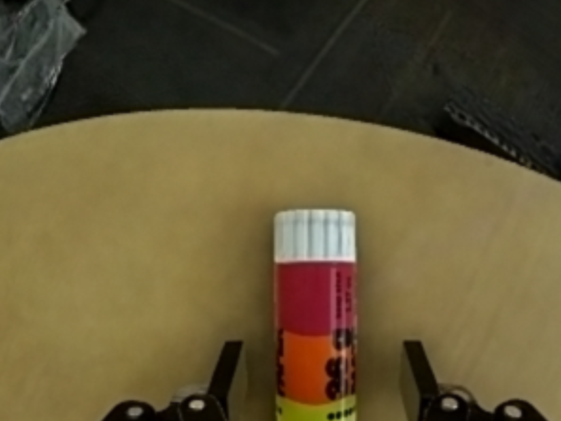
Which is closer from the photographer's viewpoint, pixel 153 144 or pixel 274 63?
pixel 153 144

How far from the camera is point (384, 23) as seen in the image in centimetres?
95.8

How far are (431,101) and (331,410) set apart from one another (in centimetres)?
89.0

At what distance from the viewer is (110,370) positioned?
0.18 meters

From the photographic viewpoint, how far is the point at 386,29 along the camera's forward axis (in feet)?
3.14

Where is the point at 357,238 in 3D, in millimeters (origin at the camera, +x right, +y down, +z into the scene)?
(31, 11, 181)

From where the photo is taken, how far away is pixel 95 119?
0.642 ft

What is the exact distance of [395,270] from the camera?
178 millimetres

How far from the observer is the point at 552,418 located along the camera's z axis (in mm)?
164

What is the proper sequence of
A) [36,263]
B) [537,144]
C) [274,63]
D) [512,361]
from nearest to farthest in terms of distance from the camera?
[512,361], [36,263], [537,144], [274,63]

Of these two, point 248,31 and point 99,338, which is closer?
point 99,338

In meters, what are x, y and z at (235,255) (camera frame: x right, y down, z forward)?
(-0.018, 0.018, 0.183)

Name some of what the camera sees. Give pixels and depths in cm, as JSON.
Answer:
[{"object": "glue stick", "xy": [303, 369], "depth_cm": 14.8}]

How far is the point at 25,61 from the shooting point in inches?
37.06

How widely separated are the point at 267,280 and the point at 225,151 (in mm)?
55

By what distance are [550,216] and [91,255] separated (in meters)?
0.20

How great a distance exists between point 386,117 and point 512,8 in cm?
45.1

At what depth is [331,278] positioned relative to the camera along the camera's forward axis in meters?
0.15
